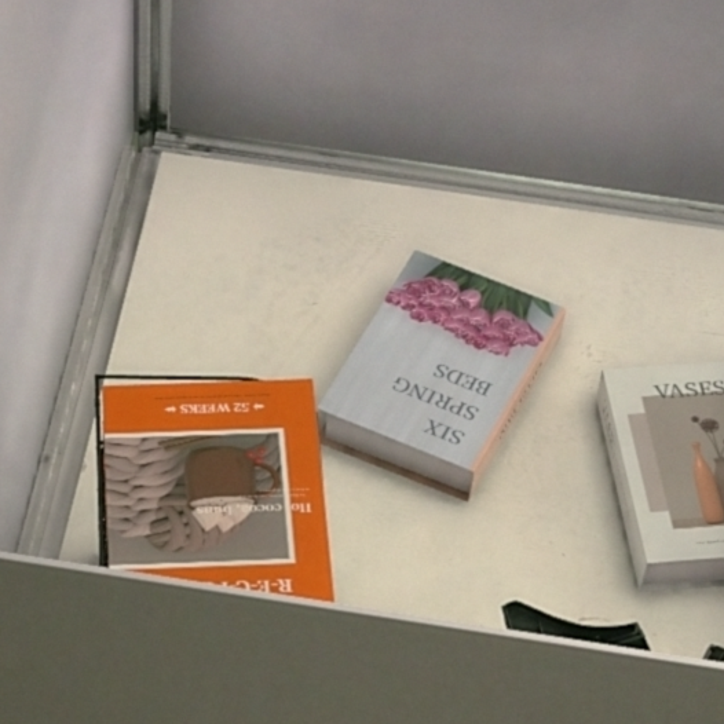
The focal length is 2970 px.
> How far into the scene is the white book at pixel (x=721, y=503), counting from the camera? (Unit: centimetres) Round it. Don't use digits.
two hundred sixty-five centimetres
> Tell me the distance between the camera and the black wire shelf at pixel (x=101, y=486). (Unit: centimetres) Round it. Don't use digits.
two hundred thirty-seven centimetres
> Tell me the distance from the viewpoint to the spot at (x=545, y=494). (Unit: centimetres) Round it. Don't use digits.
two hundred seventy centimetres
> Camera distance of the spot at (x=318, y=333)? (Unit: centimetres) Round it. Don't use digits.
two hundred eighty-one centimetres
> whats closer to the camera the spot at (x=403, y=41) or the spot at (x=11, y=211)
the spot at (x=11, y=211)
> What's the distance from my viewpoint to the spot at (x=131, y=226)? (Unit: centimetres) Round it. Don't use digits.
two hundred ninety-two centimetres
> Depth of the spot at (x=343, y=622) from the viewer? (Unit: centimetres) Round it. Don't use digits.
one hundred forty-eight centimetres
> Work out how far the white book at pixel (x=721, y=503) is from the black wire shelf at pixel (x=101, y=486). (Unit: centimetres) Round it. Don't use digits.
sixty centimetres
